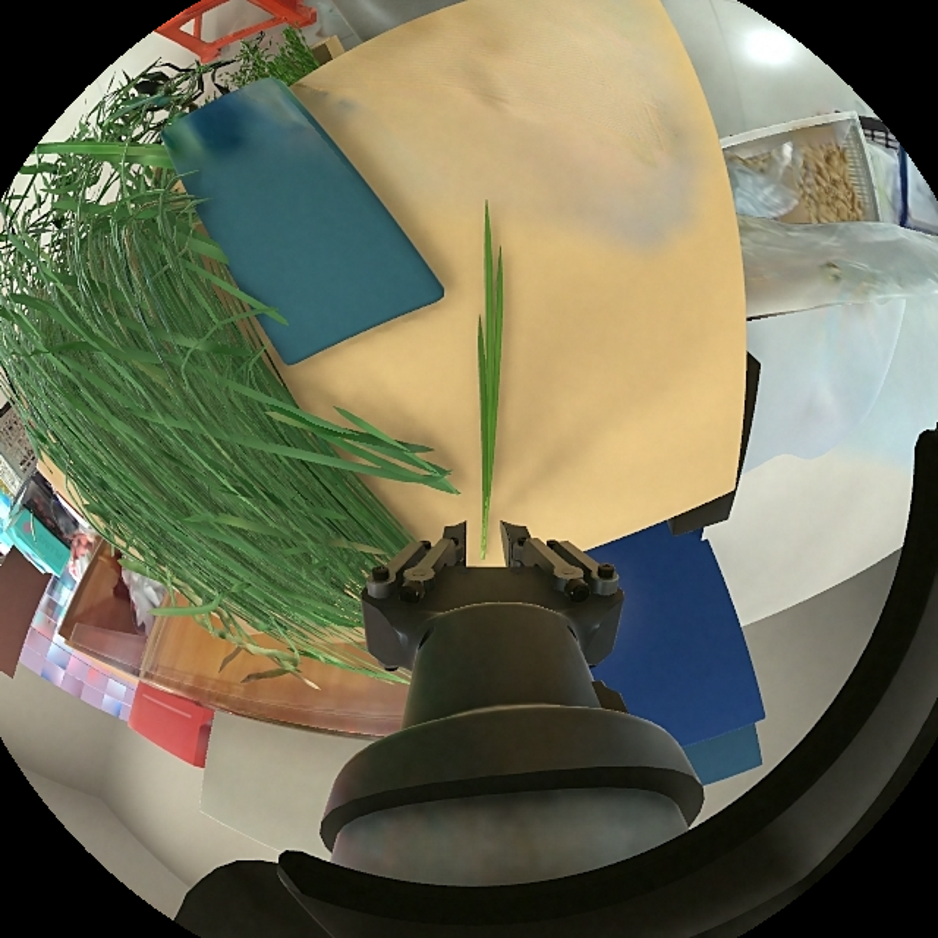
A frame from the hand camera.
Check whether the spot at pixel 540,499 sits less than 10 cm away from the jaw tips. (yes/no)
yes

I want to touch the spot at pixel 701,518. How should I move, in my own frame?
20.8 cm to the right, 2.1 cm down and 6.2 cm forward in the hand's frame.

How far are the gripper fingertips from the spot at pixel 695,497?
Estimated at 15.9 cm.

